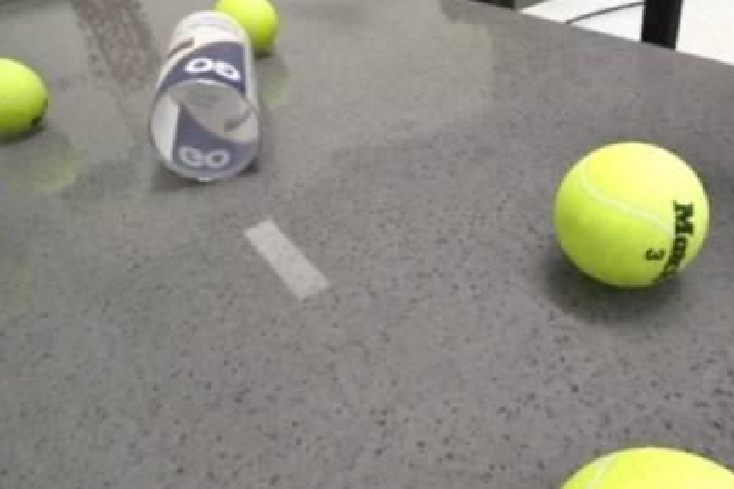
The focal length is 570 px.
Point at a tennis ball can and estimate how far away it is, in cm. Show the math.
Pixel: (206, 51)
Opposite edges: (155, 95), (257, 95)
Size in the image = 257 - 155 = 102 px
Physical size: about 6.9 cm
Depth = focal length * physical size / size in the image = 570 * 6.9 / 102 = 38.6 cm
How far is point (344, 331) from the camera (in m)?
0.274
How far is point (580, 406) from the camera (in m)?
0.226
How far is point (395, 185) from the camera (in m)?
0.376
